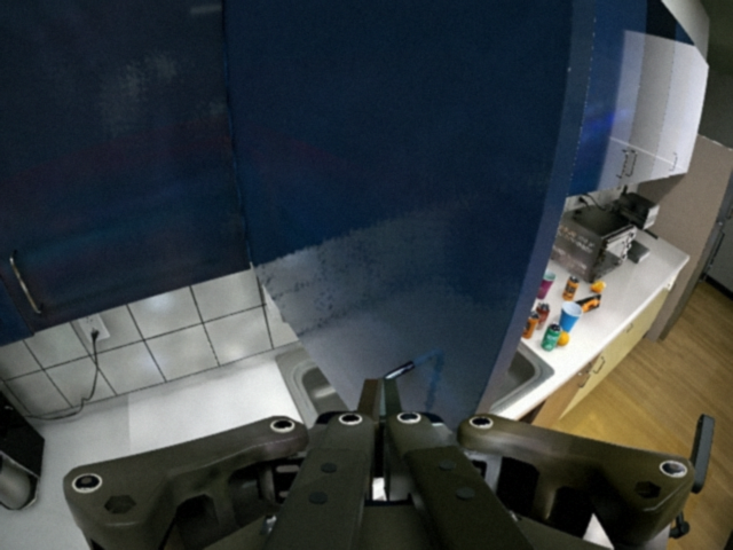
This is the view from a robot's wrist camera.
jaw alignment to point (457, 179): Right by 0.031 meters, up by 0.087 meters
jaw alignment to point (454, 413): Right by 0.045 meters, down by 0.032 meters
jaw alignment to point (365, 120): Left by 0.005 meters, up by 0.128 meters
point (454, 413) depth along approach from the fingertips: 0.055 meters
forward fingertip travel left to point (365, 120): 0.047 meters
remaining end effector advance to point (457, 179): 0.007 meters
